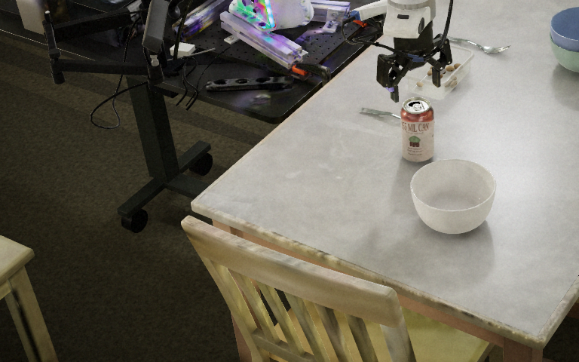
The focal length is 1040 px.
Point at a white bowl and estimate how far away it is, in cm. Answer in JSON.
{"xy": [449, 190], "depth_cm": 198.0}
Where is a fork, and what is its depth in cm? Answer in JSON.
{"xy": [485, 48], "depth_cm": 239.3}
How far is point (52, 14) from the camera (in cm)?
265.3
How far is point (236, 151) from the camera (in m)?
3.475
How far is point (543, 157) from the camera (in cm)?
205.8
